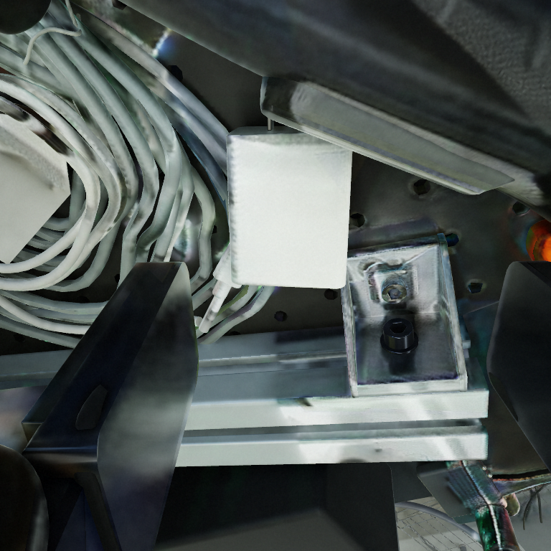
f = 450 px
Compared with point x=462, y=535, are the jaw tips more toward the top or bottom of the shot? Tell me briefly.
The jaw tips are nearer the top of the shot than point x=462, y=535.
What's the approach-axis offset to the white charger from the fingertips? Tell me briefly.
About 6.6 cm, forward only.
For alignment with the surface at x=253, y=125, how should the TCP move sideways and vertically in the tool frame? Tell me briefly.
1.7 cm left and 1.9 cm up in the gripper's frame.
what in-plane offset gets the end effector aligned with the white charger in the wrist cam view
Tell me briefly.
Translate 1.0 cm left and 0.7 cm up.
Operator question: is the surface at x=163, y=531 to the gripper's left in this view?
Yes
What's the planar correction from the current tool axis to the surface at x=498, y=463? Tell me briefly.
Shift it 11.8 cm right and 16.8 cm down.
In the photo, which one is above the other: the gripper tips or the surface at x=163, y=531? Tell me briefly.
The gripper tips appear above the surface at x=163, y=531 in the photo.
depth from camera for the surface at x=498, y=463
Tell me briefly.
Approximately 25.7 cm.
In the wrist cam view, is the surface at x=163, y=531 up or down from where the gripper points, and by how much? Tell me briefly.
The surface at x=163, y=531 is 17.3 cm down.
